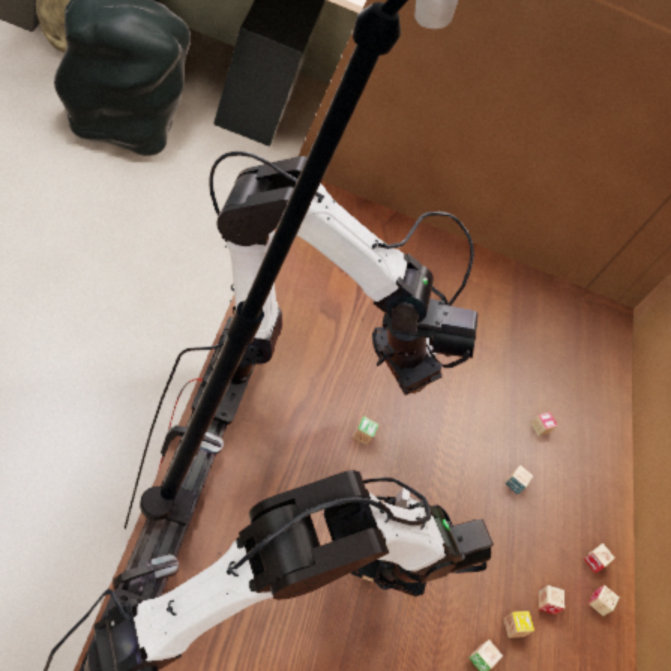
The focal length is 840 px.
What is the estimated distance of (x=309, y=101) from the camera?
313.4 centimetres

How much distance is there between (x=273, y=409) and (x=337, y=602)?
1.085 feet

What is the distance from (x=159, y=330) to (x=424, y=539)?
4.917ft

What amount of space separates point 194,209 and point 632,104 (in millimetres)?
1495

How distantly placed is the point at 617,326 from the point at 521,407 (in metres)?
0.371

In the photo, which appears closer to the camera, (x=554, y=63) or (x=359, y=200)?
(x=554, y=63)

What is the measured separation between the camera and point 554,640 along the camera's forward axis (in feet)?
4.426

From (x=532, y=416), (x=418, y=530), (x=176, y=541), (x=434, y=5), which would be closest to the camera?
(x=434, y=5)

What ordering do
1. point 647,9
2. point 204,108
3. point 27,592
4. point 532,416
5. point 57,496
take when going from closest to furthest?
point 647,9, point 532,416, point 27,592, point 57,496, point 204,108

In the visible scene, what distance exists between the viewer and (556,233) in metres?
1.763

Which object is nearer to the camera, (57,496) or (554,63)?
(554,63)

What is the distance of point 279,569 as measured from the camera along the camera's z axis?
2.788ft

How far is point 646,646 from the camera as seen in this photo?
1.366m

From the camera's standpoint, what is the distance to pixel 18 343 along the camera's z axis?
2175 mm

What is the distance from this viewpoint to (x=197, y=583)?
0.927m

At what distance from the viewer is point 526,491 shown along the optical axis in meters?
1.495

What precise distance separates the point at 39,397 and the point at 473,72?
131.3 cm

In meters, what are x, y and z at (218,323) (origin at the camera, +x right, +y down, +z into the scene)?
(-0.335, -0.035, 2.414)

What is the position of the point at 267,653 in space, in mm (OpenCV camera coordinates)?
(-94, 442, 1194)

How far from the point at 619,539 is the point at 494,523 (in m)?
0.242

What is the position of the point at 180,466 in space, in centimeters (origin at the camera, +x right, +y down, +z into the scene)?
(-20.9, 17.6, 114.7)

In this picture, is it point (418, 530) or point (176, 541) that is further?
point (176, 541)

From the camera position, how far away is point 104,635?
103.3 cm
